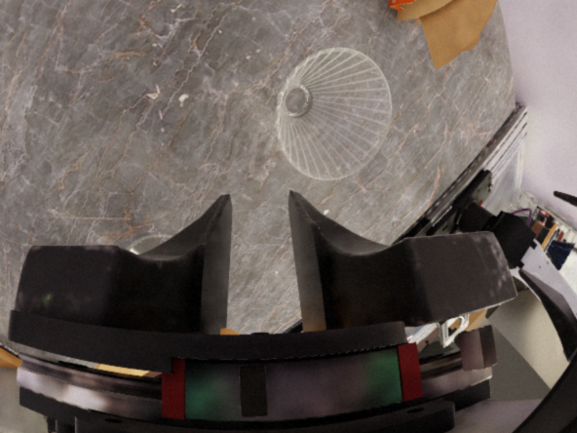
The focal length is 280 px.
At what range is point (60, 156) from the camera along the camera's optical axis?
17.7cm

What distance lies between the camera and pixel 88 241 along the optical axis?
22.5cm

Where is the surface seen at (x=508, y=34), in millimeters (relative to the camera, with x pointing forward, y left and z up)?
(352, -449, 355)

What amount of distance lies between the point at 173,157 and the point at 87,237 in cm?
12.1

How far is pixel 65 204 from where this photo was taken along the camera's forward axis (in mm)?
198

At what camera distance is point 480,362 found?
29 millimetres

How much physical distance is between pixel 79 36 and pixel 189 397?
244 millimetres

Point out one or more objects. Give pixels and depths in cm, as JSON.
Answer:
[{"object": "coffee filter", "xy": [463, 11], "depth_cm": 16.7}, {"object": "clear ribbed dripper", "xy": [333, 103], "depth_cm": 22.4}]

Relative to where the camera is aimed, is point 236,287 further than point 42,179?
Yes

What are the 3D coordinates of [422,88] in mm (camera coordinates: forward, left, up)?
(297, -170, 158)

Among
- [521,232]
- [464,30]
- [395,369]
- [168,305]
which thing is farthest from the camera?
[521,232]

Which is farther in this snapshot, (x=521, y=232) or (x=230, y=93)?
(x=521, y=232)

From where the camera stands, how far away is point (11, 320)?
24 millimetres

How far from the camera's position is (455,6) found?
0.172m

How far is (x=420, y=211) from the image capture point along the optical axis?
0.416 meters

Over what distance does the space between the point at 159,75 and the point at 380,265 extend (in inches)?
8.58

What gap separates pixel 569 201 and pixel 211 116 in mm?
345

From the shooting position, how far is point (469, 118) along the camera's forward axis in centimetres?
36.3
